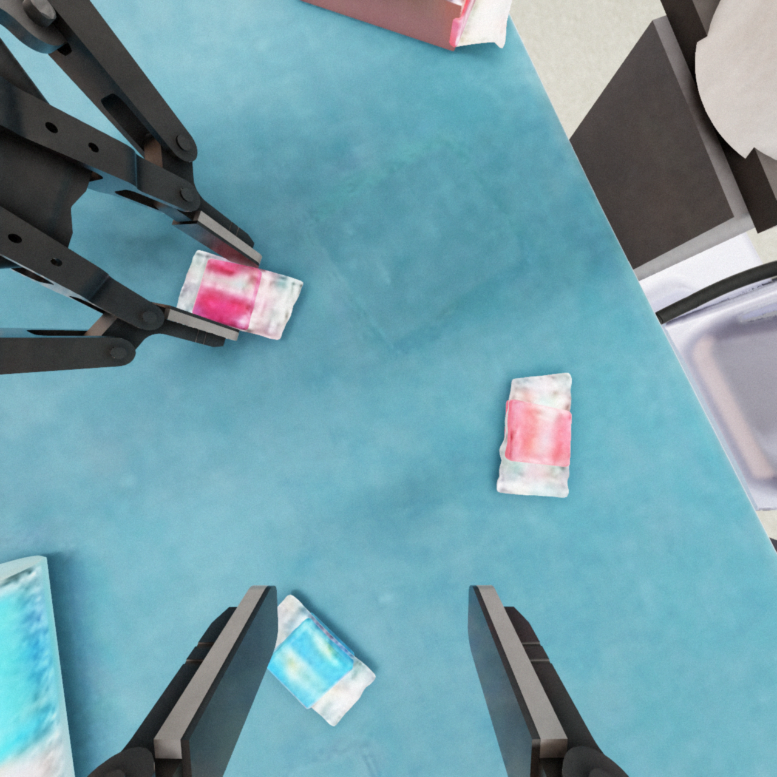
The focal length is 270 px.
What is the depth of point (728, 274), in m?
0.53
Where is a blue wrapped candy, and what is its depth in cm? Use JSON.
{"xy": [333, 679], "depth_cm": 15.0}
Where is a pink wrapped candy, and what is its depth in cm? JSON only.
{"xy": [272, 304], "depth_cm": 16.2}
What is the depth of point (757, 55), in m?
0.14
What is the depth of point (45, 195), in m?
0.09
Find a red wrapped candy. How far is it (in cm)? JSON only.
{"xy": [545, 461], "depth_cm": 15.3}
